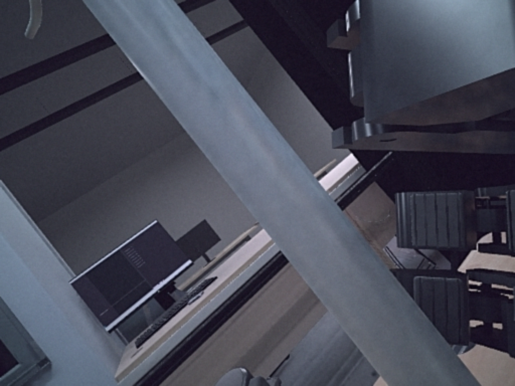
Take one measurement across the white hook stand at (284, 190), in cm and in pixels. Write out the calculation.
True span ~ 1.8 cm
Edge pixels: (253, 215), (309, 170)
Span in pixels = sqrt((309 - 253)**2 + (215 - 170)**2) = 72 px
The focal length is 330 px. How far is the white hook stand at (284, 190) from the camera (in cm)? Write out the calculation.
Depth = focal length * true span / span in pixels = 330 * 1.8 / 72 = 8.2 cm
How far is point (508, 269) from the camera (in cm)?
48.0
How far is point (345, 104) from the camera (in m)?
1.53
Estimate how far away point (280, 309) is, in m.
1.40
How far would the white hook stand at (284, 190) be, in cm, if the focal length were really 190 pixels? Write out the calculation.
Depth = focal length * true span / span in pixels = 190 * 1.8 / 72 = 4.8 cm
